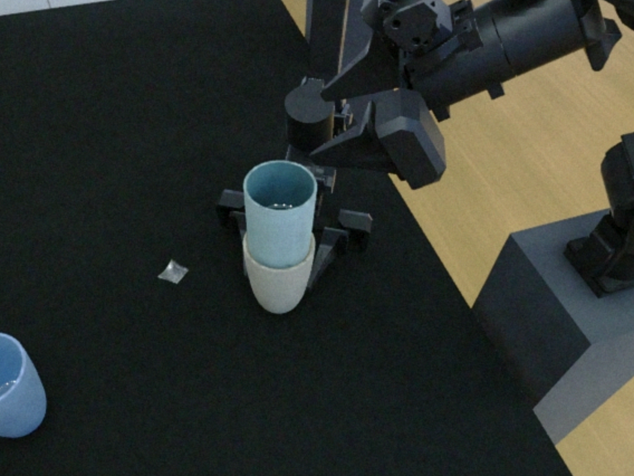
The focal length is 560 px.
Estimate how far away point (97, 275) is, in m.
0.709
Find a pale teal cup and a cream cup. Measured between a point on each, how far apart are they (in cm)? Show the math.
Pale teal cup: at (288, 186), depth ≈ 58.5 cm
Cream cup: at (275, 294), depth ≈ 62.2 cm
Offset across the image ≈ 11.8 cm
Depth offset = 62.2 - 58.5 = 3.7 cm
Distance = sqrt(offset across the image^2 + depth offset^2) = sqrt(11.8^2 + 3.7^2) = 12.4 cm
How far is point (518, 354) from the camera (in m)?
0.635
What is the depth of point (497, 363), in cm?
63.9
